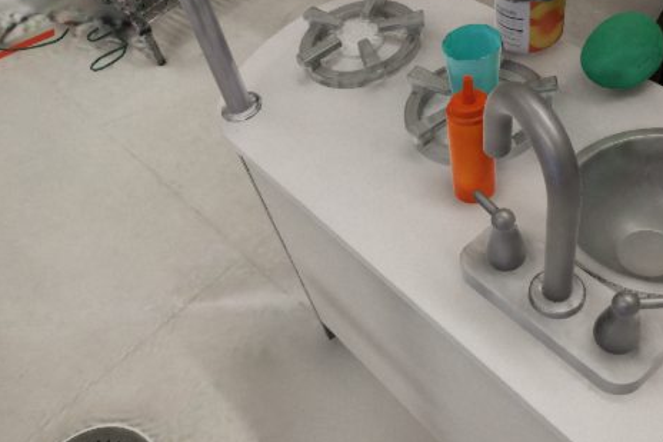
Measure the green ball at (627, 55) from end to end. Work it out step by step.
Actual size ≈ 6.3 cm
Edges: (597, 25), (650, 78)
Size in pixels = sqrt((650 - 597)^2 + (78 - 25)^2) = 75 px
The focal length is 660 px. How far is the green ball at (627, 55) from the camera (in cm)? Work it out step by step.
Distance from the camera = focal length * actual size / size in pixels = 660 * 6.3 / 75 = 55.4 cm
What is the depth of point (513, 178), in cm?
55.6
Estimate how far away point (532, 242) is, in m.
0.497
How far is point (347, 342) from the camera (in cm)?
91.3
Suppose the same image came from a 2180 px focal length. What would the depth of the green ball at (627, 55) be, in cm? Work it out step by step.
Distance from the camera = focal length * actual size / size in pixels = 2180 * 6.3 / 75 = 183.1 cm
